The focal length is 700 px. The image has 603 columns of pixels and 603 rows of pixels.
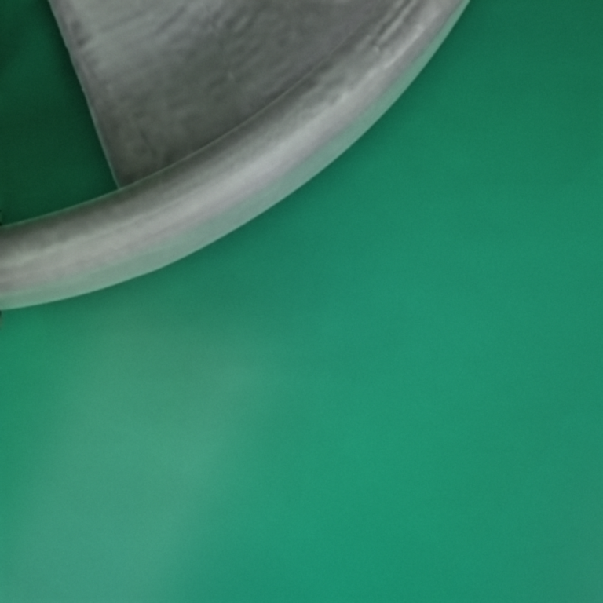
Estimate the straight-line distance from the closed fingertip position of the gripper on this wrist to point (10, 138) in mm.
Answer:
44

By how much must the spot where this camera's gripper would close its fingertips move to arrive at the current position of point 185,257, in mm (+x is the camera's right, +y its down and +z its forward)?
(51, -5, 25)

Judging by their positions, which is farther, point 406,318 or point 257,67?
point 406,318

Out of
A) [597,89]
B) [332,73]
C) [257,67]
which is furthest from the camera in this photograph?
[597,89]

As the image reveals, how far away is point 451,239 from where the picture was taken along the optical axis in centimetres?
18.6

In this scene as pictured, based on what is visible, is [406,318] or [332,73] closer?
[332,73]

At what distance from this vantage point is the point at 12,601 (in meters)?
0.188

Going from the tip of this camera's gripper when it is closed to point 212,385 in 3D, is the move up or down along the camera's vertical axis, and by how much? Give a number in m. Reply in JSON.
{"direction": "down", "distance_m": 0.029}

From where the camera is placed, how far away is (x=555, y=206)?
0.186 m

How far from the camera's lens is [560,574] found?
18.8 cm

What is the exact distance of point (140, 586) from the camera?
7.40 inches

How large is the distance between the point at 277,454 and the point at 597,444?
0.085 m

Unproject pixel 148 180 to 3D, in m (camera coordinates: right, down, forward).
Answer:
(-0.029, -0.023, 0.134)

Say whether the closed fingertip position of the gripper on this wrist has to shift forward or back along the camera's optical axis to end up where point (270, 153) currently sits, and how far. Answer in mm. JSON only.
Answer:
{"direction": "back", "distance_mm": 29}

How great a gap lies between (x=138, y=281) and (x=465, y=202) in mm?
89

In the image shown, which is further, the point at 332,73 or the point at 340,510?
the point at 340,510

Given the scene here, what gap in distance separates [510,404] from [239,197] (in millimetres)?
98

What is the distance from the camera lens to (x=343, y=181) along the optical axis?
0.186 metres

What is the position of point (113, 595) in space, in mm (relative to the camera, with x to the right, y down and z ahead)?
(-51, 79, 188)

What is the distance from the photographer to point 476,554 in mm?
188

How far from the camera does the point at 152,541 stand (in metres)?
0.188

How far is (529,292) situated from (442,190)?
0.117 feet

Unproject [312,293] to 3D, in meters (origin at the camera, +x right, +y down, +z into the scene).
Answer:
(0.003, -0.002, 0.186)

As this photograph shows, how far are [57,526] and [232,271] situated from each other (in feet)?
0.272

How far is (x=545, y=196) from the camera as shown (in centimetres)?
18.6

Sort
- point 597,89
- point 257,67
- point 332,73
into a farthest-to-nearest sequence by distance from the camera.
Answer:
point 597,89, point 257,67, point 332,73

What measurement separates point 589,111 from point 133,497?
6.26 inches
